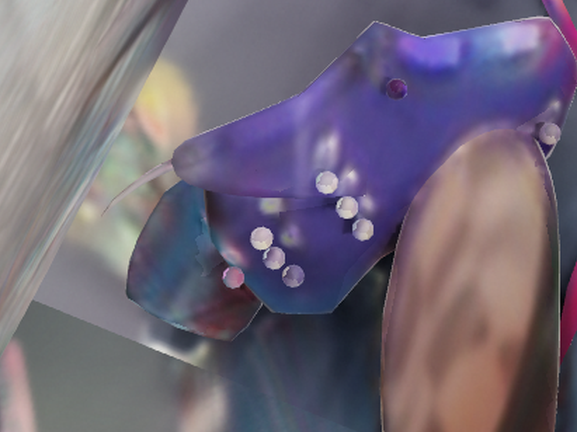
camera depth of the purple beaded craft at <263, 183>	0.781 m.
the point at <122, 126> camera depth	0.882 m.
line length the purple beaded craft at <263, 183> to the point at <186, 310>	0.073 m.
